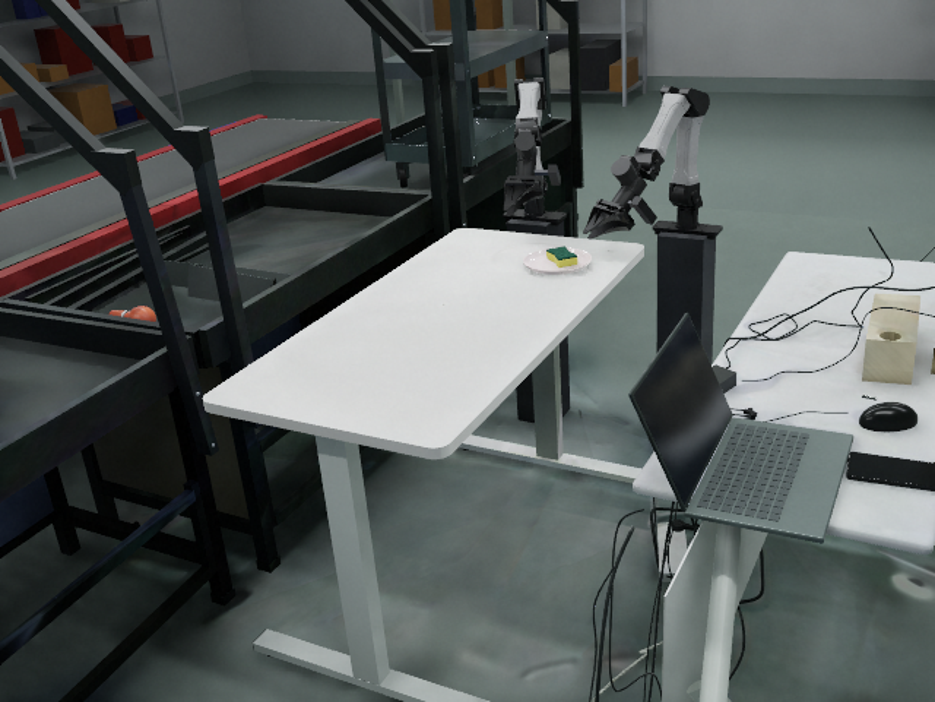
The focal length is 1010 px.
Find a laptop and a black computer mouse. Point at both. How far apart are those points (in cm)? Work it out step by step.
Laptop: pixel (786, 464), depth ≈ 170.8 cm
Black computer mouse: pixel (883, 417), depth ≈ 179.2 cm
Difference across the image ≈ 21.1 cm
Depth difference = 179.2 - 170.8 = 8.4 cm
Distance = √(difference across the image² + depth difference²) = √(21.1² + 8.4²) = 22.7 cm
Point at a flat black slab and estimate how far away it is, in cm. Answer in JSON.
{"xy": [907, 470], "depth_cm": 166.5}
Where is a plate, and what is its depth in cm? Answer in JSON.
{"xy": [539, 265], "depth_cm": 274.5}
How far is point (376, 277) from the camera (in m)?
3.63
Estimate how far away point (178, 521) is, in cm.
311.2
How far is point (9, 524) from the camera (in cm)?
279.5
